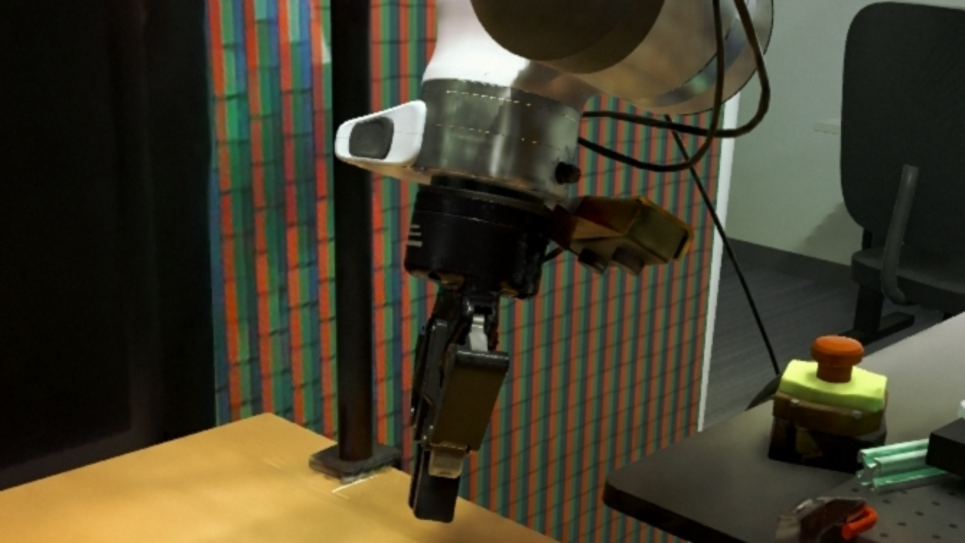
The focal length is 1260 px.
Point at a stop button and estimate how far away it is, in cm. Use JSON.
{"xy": [834, 420], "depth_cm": 96.2}
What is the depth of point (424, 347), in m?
0.69
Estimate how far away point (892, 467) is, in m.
0.91
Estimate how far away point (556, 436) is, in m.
1.71
